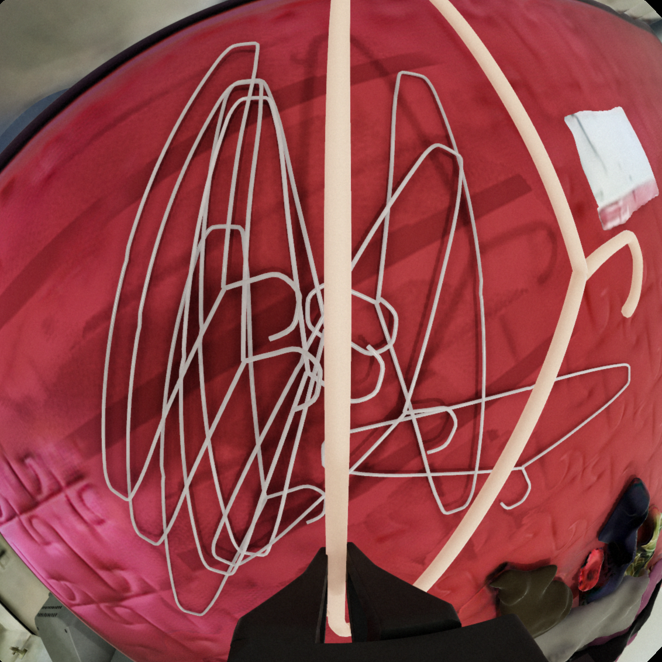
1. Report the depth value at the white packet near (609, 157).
roughly 235 mm
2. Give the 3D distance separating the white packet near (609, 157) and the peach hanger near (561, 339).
roughly 326 mm
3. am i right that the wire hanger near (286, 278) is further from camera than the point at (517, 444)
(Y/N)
Y
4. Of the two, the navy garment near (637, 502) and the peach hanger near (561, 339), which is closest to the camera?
the peach hanger
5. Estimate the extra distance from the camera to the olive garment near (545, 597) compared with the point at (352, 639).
roughly 176 mm
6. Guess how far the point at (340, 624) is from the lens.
roughly 112 mm
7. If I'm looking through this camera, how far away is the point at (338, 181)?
roughly 92 mm
